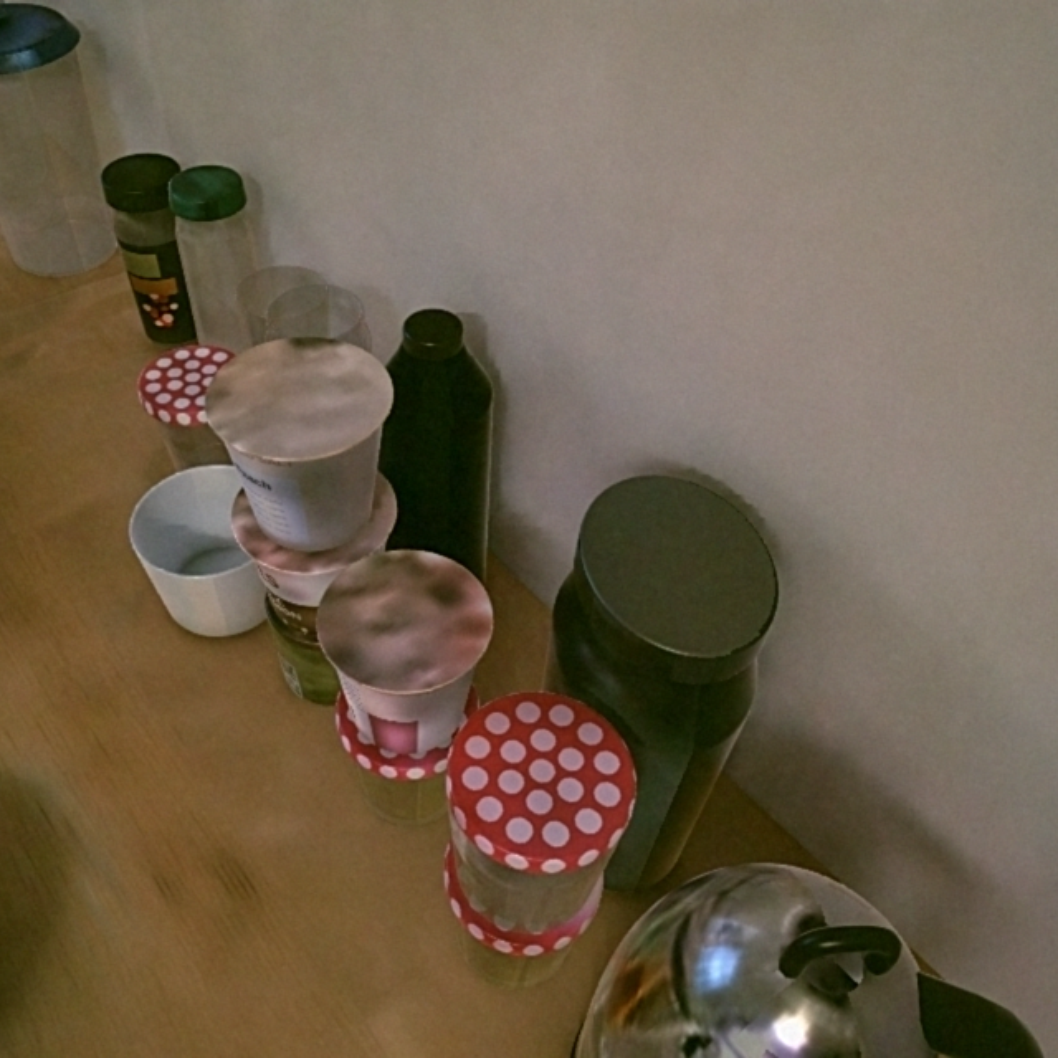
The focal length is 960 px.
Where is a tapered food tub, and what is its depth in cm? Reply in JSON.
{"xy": [270, 407], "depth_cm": 46.6}
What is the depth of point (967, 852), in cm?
45.7
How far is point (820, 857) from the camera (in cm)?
55.5
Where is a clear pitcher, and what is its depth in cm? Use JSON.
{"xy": [38, 182], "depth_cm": 87.9}
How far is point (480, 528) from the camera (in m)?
0.622
